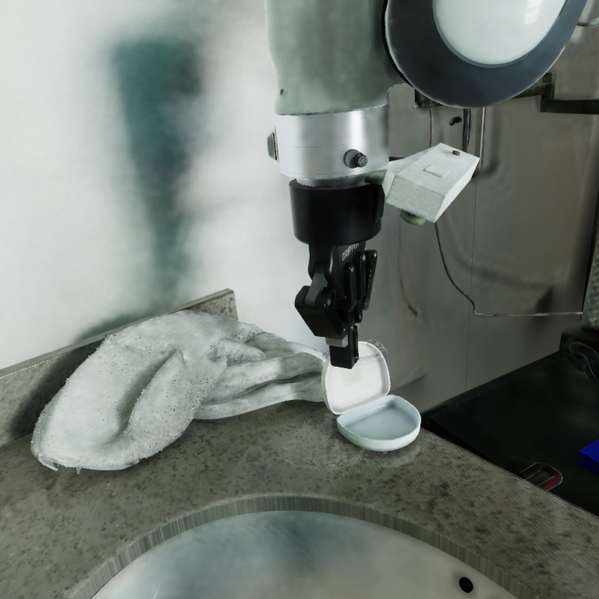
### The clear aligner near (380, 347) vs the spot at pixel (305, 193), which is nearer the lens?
spot at pixel (305, 193)

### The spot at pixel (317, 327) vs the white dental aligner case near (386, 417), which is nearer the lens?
spot at pixel (317, 327)

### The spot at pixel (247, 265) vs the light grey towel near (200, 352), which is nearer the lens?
light grey towel near (200, 352)

